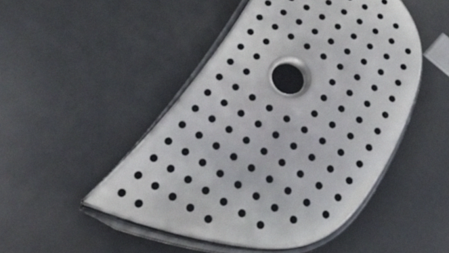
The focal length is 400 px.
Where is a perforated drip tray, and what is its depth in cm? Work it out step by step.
Location: (317, 84)
Opposite edges: (207, 62), (374, 184)
Span in the image = √((374 − 207)² + (184 − 62)²) = 207 px
True span ≈ 9.1 cm
Distance from the camera = focal length × true span ÷ span in the image = 400 × 9.1 ÷ 207 = 17.6 cm
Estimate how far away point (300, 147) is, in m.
0.178
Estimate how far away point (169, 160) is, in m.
0.168
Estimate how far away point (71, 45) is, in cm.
20.9
